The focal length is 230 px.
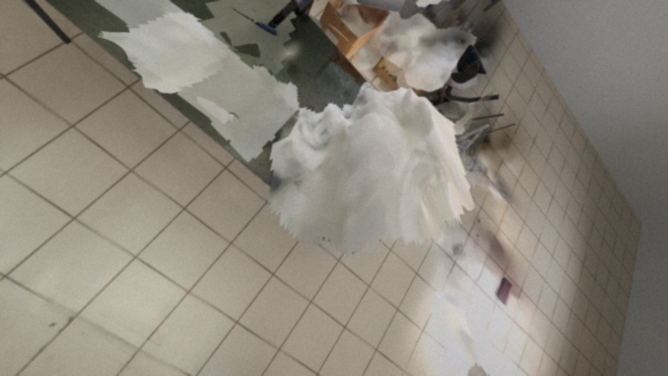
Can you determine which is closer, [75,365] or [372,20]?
[75,365]

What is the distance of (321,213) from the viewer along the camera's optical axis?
3.120ft

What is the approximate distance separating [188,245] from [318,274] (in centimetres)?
87.5

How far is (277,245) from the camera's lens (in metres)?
1.618

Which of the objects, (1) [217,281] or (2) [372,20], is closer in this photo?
(1) [217,281]

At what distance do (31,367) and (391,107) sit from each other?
210.0 centimetres

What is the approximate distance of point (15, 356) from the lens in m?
1.094

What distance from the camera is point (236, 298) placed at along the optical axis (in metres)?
1.485

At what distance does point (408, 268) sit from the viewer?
2.041 meters

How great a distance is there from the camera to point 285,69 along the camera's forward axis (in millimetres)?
1052

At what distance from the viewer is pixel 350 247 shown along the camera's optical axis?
928 mm

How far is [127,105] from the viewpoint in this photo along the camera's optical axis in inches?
53.70

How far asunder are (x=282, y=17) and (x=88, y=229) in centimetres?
144.7

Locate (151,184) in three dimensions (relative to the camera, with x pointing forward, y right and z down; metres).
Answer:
(1.371, -1.067, -0.018)

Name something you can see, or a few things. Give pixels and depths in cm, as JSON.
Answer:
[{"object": "white sheet", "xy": [210, 63], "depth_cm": 82.0}]

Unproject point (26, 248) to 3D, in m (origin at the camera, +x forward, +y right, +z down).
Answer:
(1.144, -1.503, 0.295)

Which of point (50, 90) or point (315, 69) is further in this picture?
point (50, 90)

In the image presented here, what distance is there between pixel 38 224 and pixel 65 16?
1035mm
